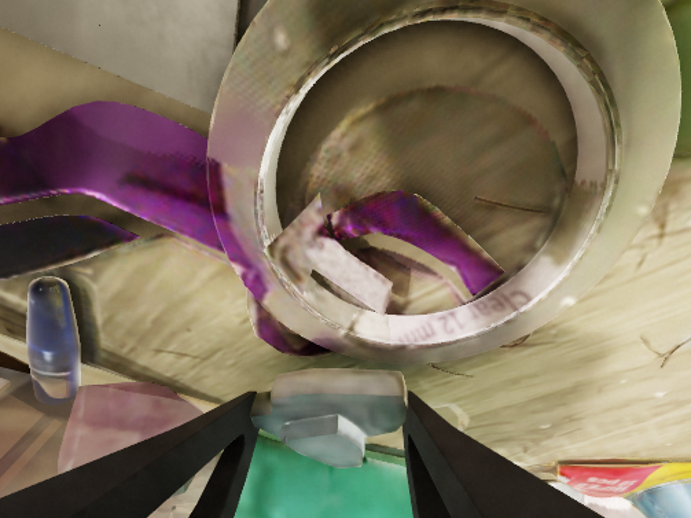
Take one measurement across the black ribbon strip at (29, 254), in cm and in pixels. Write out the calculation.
True span ≈ 1.4 cm
Edge pixels: (21, 221), (34, 273)
Span in pixels = √((34 - 21)² + (273 - 221)²) = 54 px
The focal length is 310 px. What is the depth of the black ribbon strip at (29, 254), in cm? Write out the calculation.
Depth = focal length · true span / span in pixels = 310 · 1.4 / 54 = 8.0 cm
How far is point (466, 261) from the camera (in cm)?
8.6
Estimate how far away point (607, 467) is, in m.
0.178
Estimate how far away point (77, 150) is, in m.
0.065
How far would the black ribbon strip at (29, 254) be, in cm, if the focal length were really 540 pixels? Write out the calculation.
Depth = focal length · true span / span in pixels = 540 · 1.4 / 54 = 14.0 cm
